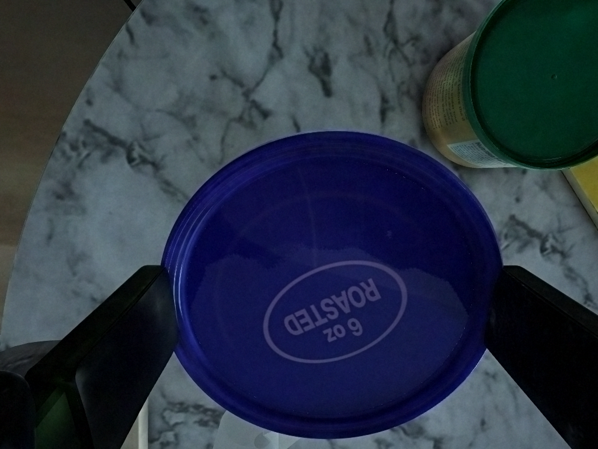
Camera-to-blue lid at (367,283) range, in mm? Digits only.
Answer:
81
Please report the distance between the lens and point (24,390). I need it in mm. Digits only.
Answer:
39
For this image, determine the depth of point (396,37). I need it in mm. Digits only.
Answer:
209
